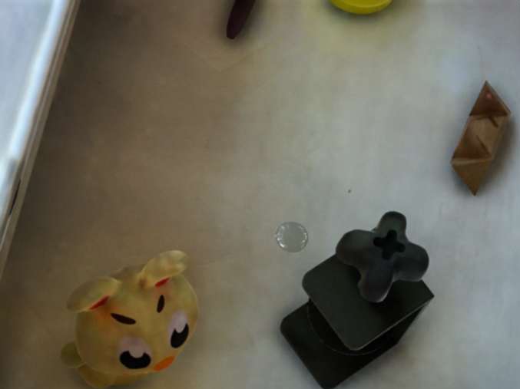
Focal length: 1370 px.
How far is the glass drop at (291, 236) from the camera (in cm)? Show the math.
Real span ≈ 1.9 cm
Edge pixels: (279, 224), (303, 248)
Span in the image = sqrt((303 - 279)^2 + (248 - 224)^2) = 34 px
Distance from the camera = focal length * real span / span in the image = 1370 * 1.9 / 34 = 76.6 cm
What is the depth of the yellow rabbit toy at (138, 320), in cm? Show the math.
Real span ≈ 7.3 cm
Edge pixels: (61, 349), (197, 299)
Span in the image = sqrt((197 - 61)^2 + (349 - 299)^2) = 145 px
Distance from the camera = focal length * real span / span in the image = 1370 * 7.3 / 145 = 69.0 cm
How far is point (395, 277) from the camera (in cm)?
64.2
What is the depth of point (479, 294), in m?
0.772
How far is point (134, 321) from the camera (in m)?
0.631
